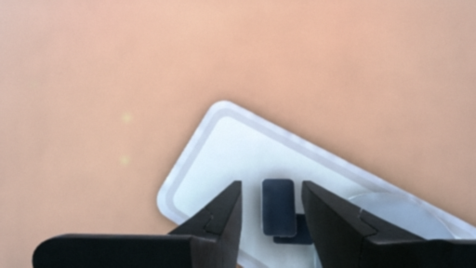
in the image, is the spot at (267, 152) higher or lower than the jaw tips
higher
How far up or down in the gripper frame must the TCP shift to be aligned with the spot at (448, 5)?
up: 4.4 in
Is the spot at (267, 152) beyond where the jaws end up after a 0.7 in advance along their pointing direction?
yes
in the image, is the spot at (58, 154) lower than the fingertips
no
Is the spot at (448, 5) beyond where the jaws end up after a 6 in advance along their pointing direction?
no
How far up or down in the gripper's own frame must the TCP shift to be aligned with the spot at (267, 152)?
up: 0.5 in
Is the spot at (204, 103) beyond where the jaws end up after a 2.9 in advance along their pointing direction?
no
